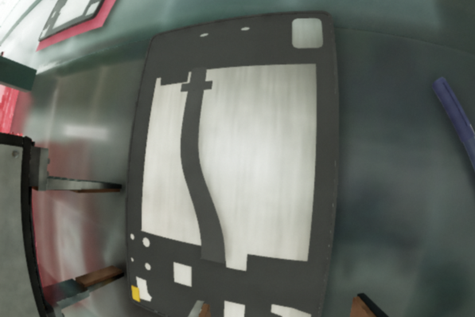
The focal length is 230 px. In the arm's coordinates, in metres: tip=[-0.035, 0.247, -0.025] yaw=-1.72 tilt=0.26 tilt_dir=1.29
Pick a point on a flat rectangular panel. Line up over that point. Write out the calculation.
Flat rectangular panel: pixel (228, 130)
Spot straight below the gripper: (290, 288)
Error right in the picture ≈ -0.042 m
Error up in the picture ≈ 0.104 m
Picture right, in the arm's axes = (cos(yaw), sin(yaw)) = (cos(-1.72), sin(-1.72)) = (-0.149, -0.989)
Picture up, in the arm's axes = (-sin(yaw), cos(yaw)) = (0.989, -0.149)
Move = error right · picture right + error up · picture up = -0.042 · (-0.149, -0.989) + 0.104 · (0.989, -0.149) = (0.109, 0.026) m
Goal = tip + move = (-0.035, 0.247) + (0.109, 0.026) = (0.074, 0.273) m
Distance to move = √(0.109² + 0.026²) = 0.112 m
Lined up before the move (within 0.02 m)? 0.112 ≥ 0.02, so no
